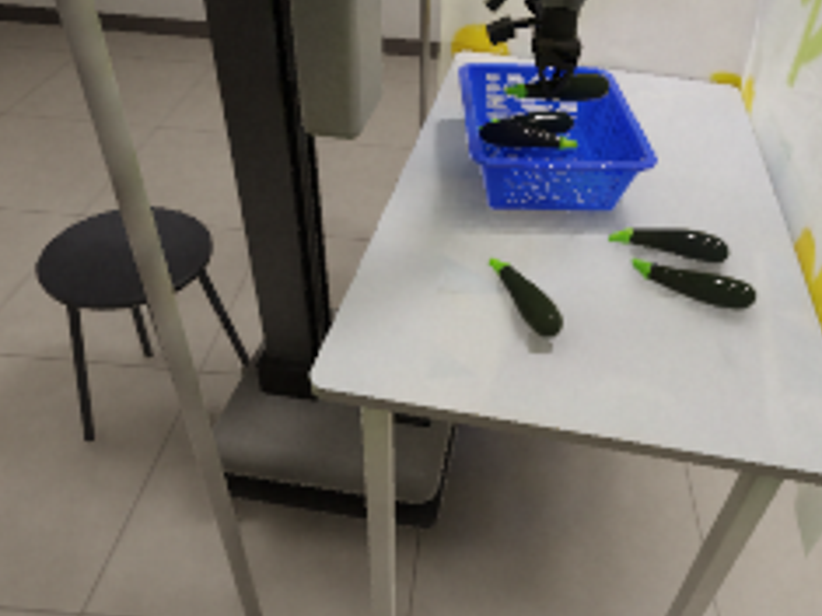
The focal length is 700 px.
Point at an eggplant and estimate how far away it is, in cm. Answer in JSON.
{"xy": [701, 243], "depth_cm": 99.8}
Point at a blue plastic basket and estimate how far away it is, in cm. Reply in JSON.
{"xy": [603, 134], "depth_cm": 120.9}
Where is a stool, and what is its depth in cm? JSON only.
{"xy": [103, 274], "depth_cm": 131.4}
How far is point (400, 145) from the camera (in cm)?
271.5
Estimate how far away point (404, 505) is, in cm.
138.2
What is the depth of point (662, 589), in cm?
139.8
